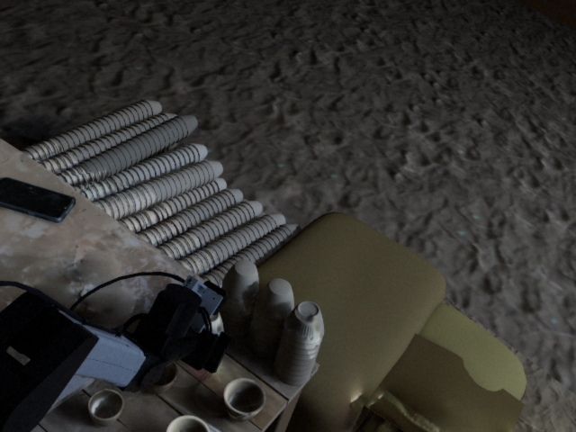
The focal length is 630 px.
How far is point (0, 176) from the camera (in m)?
1.349
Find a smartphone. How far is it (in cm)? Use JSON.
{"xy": [42, 205], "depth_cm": 129.4}
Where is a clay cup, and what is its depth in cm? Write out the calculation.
Position in the image: (301, 324)
Edges: (292, 310), (320, 339)
Span in pixels = √((320 - 292)² + (339 - 310)²) = 40 px
Actual span ≈ 6.9 cm
Depth = focal length · actual span / span in pixels = 630 · 6.9 / 40 = 108.7 cm
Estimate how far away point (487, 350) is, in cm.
162.1
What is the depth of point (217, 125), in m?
2.589
